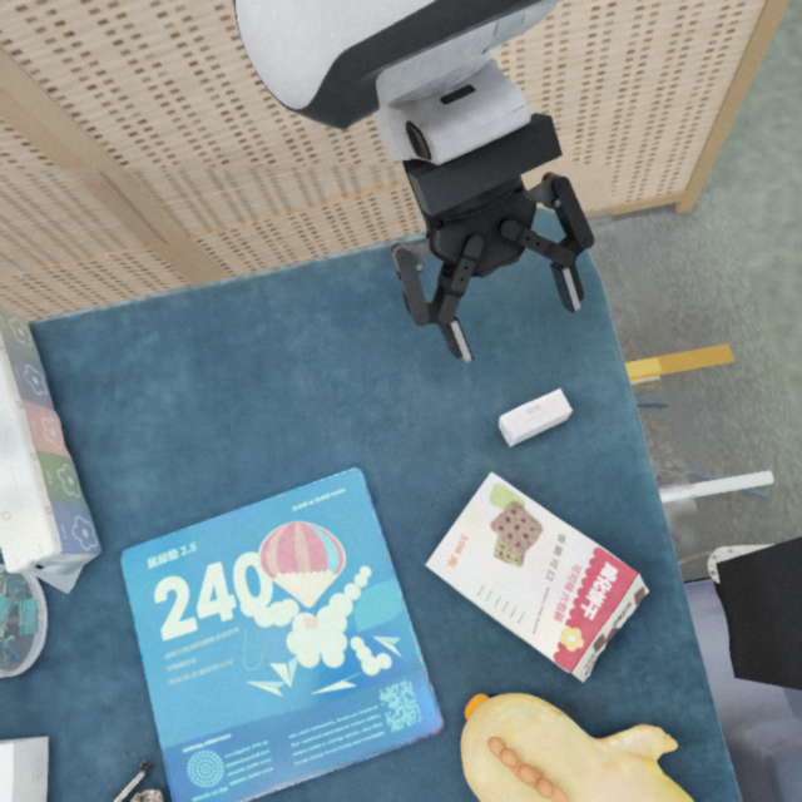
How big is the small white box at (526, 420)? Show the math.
Physical span ≈ 6.5 cm
Edge pixels: (502, 433), (566, 401)
Span in the image = sqrt((566 - 502)^2 + (433 - 401)^2) = 72 px
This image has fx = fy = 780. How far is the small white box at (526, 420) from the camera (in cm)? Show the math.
Distance = focal length * physical span / span in the image = 780 * 6.5 / 72 = 70.4 cm
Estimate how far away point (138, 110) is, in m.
1.002
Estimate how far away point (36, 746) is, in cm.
68.0
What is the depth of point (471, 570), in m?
0.653
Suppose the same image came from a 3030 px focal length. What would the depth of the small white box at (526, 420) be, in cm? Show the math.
Distance = focal length * physical span / span in the image = 3030 * 6.5 / 72 = 273.5 cm
